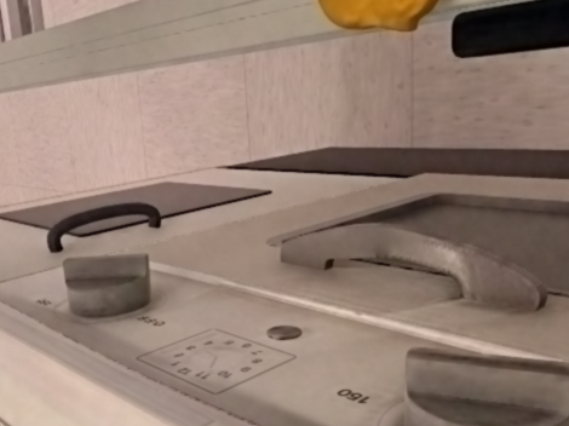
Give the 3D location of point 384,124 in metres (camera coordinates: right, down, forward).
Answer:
(0.129, -0.117, 0.920)

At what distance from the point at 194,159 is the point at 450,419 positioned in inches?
42.39

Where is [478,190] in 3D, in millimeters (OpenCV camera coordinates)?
(139, -14, 507)

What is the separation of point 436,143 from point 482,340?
0.67 m

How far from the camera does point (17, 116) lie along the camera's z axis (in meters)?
1.68

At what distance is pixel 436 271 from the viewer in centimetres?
30.3

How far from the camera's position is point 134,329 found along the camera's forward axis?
259mm

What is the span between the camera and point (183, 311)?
0.28 meters

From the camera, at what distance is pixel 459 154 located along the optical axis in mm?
783

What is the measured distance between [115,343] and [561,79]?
65.8 cm

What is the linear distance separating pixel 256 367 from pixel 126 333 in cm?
6.5

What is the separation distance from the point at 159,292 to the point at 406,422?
164 mm

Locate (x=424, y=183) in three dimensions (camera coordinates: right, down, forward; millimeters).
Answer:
(110, -22, 555)

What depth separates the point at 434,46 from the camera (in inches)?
33.62

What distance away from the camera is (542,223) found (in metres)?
0.42

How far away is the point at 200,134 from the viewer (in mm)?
1181

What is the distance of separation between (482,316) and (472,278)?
21mm

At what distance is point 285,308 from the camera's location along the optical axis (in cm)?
28.0

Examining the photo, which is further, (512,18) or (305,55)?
(305,55)
